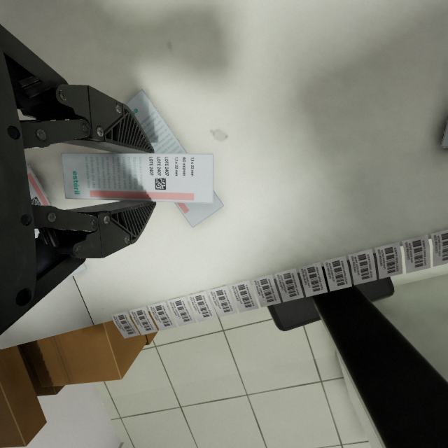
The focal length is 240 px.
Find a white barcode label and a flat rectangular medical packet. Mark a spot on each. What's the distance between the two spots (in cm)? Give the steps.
White barcode label: at (125, 321), depth ≈ 26.0 cm
Flat rectangular medical packet: at (140, 173), depth ≈ 18.6 cm
Offset across the image ≈ 15.1 cm
Depth offset = 26.0 − 18.6 = 7.4 cm
Total distance = √(offset across the image² + depth offset²) = √(15.1² + 7.4²) = 16.8 cm
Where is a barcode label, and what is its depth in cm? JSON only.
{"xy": [341, 276], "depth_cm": 22.3}
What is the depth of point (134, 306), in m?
0.26
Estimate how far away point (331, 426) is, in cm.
149.1
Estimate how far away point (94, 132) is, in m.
0.12
